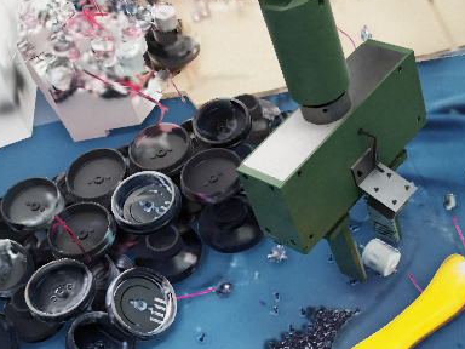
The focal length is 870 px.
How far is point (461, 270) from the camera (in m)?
0.692
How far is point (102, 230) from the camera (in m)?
0.762
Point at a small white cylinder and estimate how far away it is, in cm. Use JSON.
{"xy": [385, 265], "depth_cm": 70.5}
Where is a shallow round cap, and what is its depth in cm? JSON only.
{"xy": [35, 212], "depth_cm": 78.9}
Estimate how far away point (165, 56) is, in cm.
90.4
